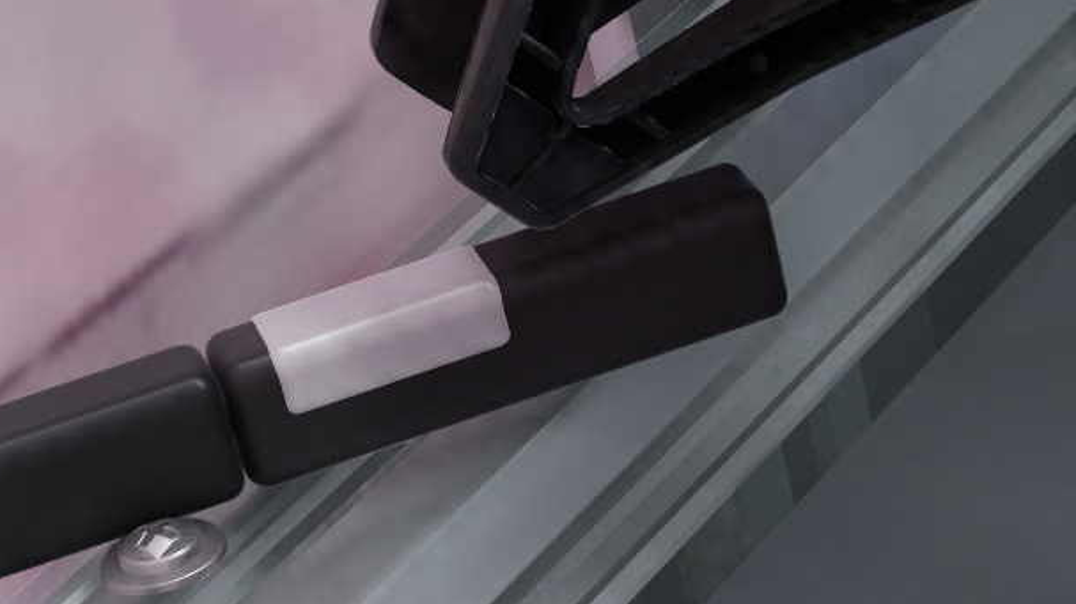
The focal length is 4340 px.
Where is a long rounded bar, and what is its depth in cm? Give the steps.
Location: (711, 240)
Endpoints: (475, 244), (527, 400)
Size in pixels = √((527 − 475)² + (400 − 244)²) = 164 px
Actual size ≈ 1.8 cm
Distance from the camera = focal length × actual size / size in pixels = 4340 × 1.8 / 164 = 47.6 cm
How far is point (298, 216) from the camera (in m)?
0.577
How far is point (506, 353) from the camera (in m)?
0.483
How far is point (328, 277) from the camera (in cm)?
58.3
